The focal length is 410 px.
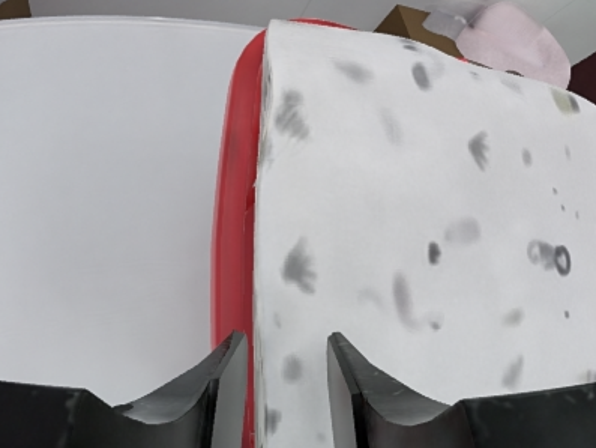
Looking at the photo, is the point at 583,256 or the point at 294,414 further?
the point at 583,256

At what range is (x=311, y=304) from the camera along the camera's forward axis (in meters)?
0.163

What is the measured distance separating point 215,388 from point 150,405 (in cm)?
1.8

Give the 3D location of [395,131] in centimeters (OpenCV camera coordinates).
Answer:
(4.6, -4.5, 19.0)

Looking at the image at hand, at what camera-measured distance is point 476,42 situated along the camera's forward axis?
1.283 metres

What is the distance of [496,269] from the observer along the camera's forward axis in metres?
0.194

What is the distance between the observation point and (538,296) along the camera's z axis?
19.7 centimetres

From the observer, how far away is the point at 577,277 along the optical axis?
8.08 inches

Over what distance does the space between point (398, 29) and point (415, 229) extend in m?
1.339

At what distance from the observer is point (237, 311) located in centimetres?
17.4

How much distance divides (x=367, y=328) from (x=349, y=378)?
0.076m

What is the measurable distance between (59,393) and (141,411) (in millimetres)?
41

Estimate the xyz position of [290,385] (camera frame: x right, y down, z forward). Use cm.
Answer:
(-0.3, 6.3, 15.2)

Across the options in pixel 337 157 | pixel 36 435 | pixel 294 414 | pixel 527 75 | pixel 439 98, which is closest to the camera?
pixel 36 435

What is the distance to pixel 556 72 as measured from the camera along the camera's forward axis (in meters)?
1.289

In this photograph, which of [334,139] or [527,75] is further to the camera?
[527,75]

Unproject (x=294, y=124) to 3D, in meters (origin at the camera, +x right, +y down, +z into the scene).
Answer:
(-0.001, -0.043, 0.173)

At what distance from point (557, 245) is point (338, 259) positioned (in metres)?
0.138

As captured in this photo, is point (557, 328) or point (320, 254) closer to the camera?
point (320, 254)

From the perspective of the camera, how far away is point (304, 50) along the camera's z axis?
18.7 cm

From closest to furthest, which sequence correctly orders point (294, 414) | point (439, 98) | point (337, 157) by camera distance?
point (294, 414), point (337, 157), point (439, 98)

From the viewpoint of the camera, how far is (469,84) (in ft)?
0.669

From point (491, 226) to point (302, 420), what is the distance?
0.135 m
